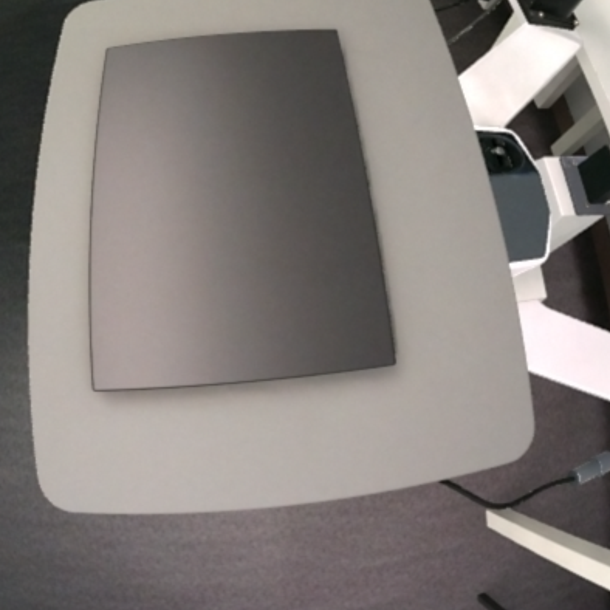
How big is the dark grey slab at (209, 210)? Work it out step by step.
Physical span ≈ 22.9 cm
Edges: (89, 220), (371, 197)
Span in pixels = √((371 − 89)² + (220 − 197)²) = 283 px
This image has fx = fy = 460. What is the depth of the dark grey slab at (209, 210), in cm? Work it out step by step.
Depth = focal length × physical span ÷ span in pixels = 460 × 22.9 ÷ 283 = 37.2 cm
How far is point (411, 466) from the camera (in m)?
0.329
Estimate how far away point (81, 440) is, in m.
0.317
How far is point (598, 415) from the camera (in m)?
1.138
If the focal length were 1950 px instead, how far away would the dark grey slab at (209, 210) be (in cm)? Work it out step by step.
Depth = focal length × physical span ÷ span in pixels = 1950 × 22.9 ÷ 283 = 157.8 cm
